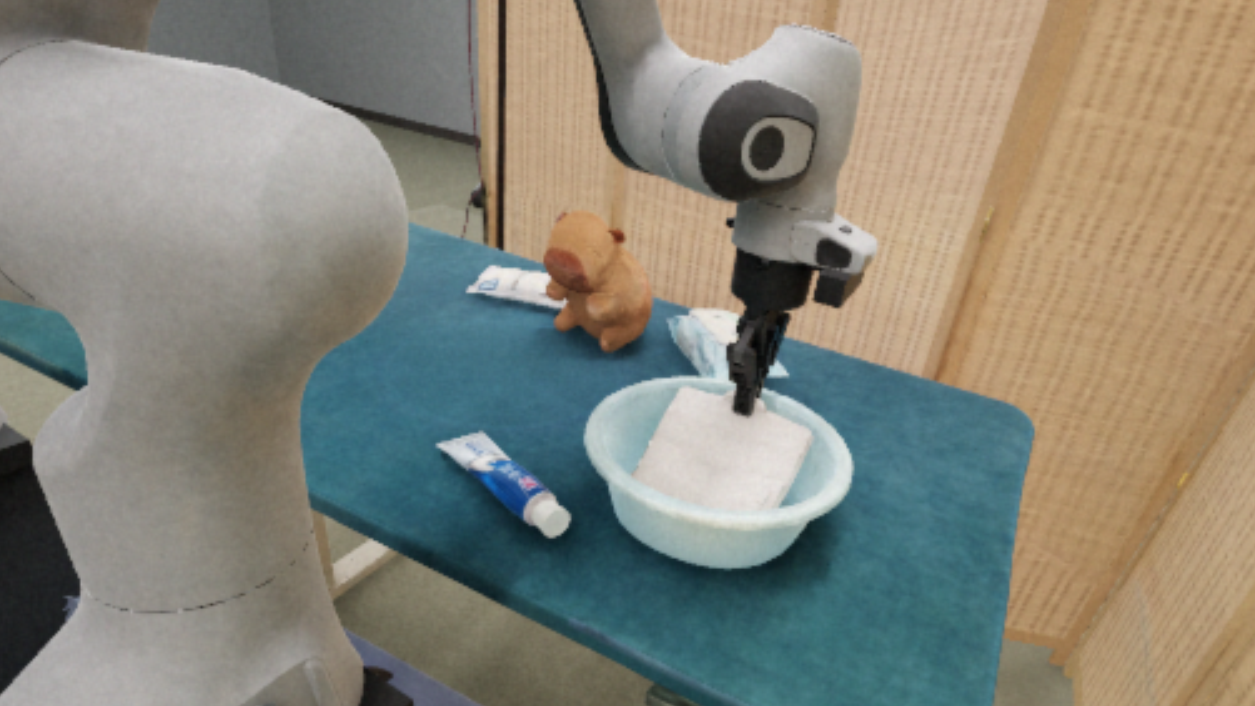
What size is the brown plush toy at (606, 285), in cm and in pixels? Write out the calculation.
Real size ≈ 16.4 cm
Endpoints: (543, 257), (651, 305)
Size in the image = sqrt((651 - 543)^2 + (305 - 257)^2) = 118 px
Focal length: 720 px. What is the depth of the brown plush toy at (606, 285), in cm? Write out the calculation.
Depth = focal length * real size / size in the image = 720 * 16.4 / 118 = 100.1 cm
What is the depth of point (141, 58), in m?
0.266
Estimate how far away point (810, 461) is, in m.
0.761
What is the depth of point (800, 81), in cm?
55.0
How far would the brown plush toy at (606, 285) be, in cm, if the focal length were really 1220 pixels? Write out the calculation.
Depth = focal length * real size / size in the image = 1220 * 16.4 / 118 = 169.6 cm
